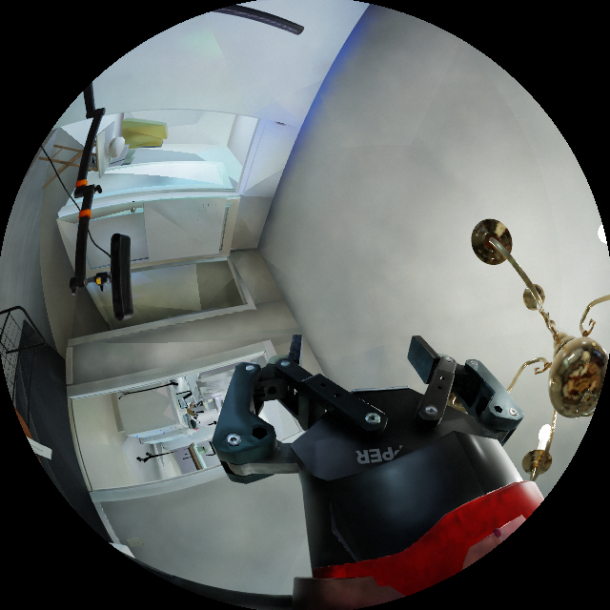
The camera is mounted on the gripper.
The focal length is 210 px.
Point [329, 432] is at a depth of 7.1 cm.
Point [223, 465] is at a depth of 6.1 cm.
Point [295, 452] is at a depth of 6.2 cm.
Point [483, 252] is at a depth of 27.6 cm.
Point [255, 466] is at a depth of 6.1 cm.
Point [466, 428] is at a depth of 6.0 cm.
